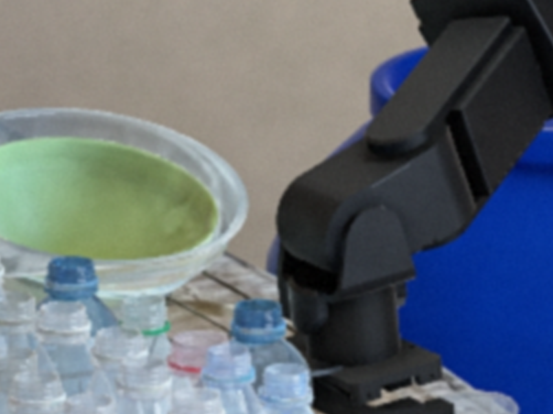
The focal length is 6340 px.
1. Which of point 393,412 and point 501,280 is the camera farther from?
Point 501,280 is the farther one.
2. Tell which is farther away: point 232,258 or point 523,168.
Point 523,168 is further.
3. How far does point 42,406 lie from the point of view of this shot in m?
It's 3.45 meters away.
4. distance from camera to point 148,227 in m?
Around 4.09 meters.
